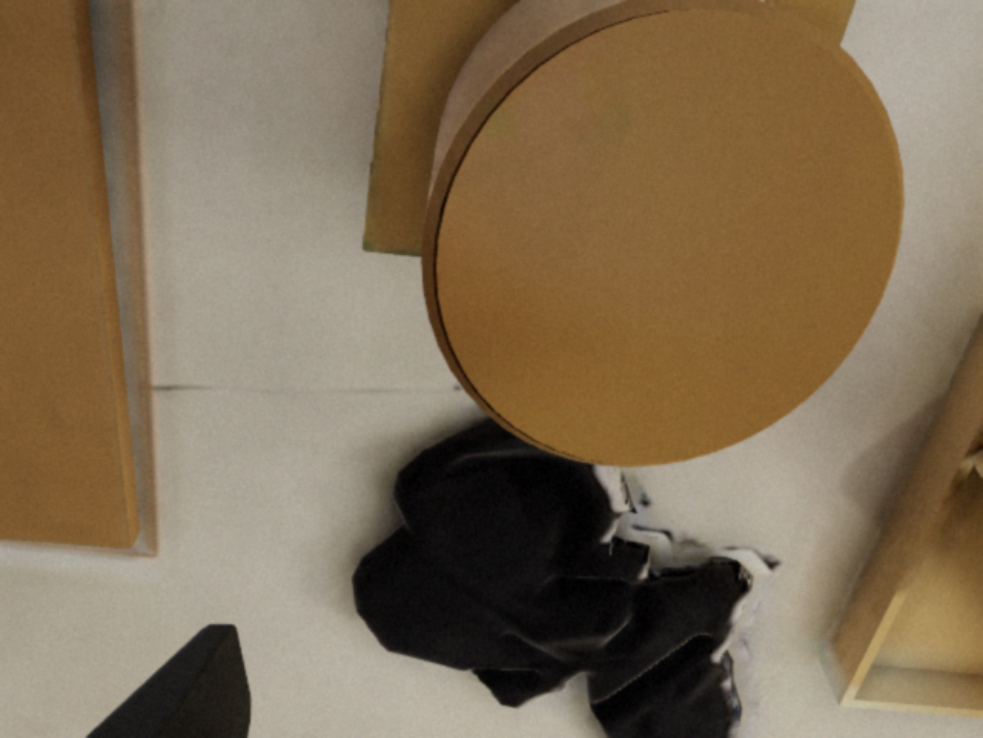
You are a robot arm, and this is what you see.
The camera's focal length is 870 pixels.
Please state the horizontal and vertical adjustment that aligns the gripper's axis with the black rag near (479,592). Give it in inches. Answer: 0.8 in left and 5.3 in down
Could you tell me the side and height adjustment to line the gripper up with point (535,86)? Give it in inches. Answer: 0.4 in left and 1.9 in up
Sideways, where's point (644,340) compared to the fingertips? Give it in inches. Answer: 0.4 in right
